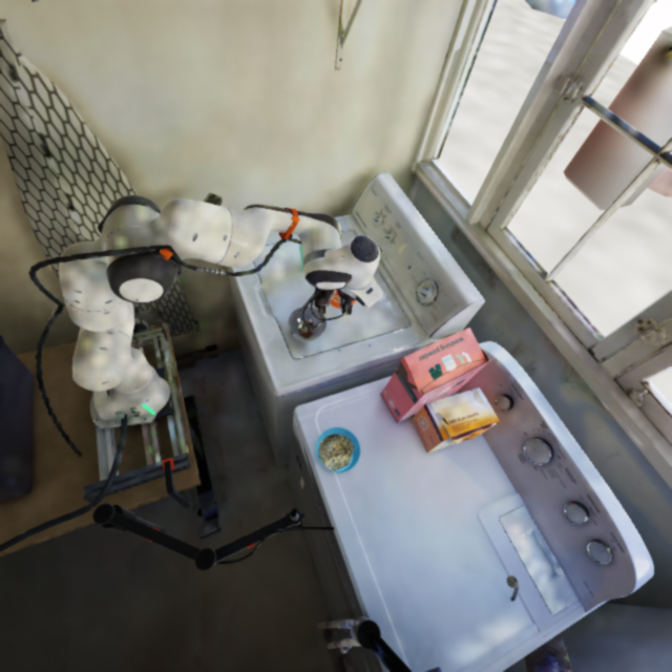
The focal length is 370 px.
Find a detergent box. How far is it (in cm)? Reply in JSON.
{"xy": [420, 381], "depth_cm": 90.3}
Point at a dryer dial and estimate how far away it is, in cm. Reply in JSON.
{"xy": [542, 453], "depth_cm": 95.3}
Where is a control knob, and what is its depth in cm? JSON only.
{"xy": [600, 549], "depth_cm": 85.1}
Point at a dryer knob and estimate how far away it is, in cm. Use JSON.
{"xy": [575, 513], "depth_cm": 89.0}
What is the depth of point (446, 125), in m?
1.419
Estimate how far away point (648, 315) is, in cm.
91.8
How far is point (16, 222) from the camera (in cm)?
112.4
